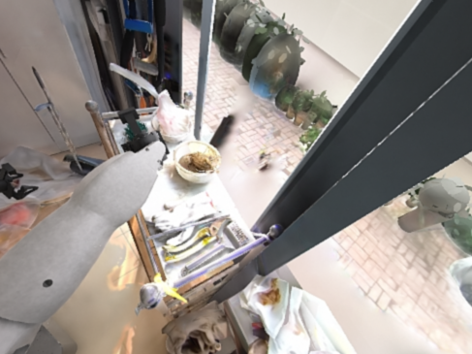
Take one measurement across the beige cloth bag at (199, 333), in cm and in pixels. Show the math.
Physical span ≈ 23.6 cm
Edge pixels: (172, 344), (228, 322)
Span in pixels = √((228 − 172)² + (344 − 322)²) = 60 px
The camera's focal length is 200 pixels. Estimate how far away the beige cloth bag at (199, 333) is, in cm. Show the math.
Depth = focal length × physical span ÷ span in pixels = 200 × 23.6 ÷ 60 = 78.7 cm
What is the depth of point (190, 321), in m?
0.776
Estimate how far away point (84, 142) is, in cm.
196.9
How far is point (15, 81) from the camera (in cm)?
135.8
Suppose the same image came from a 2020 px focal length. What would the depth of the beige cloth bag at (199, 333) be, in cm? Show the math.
Depth = focal length × physical span ÷ span in pixels = 2020 × 23.6 ÷ 60 = 794.5 cm
